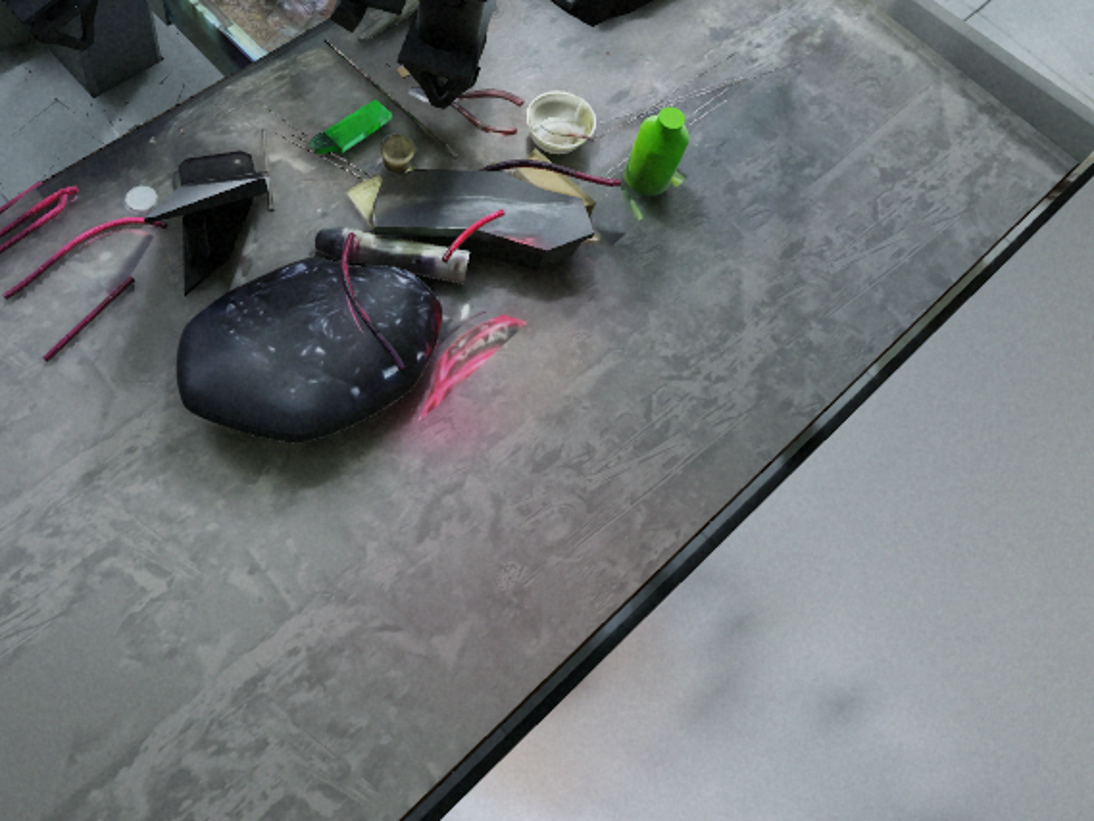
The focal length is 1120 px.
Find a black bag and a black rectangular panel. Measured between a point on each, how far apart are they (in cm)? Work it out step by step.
Black bag: pixel (291, 354), depth ≈ 90.4 cm
Black rectangular panel: pixel (216, 225), depth ≈ 99.9 cm
Offset in the image plane ≈ 13.7 cm
Depth offset = 99.9 - 90.4 = 9.5 cm
Distance = sqrt(offset in the image plane^2 + depth offset^2) = sqrt(13.7^2 + 9.5^2) = 16.7 cm
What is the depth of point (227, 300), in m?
0.933
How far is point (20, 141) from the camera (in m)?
1.566
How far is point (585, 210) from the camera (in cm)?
100.6
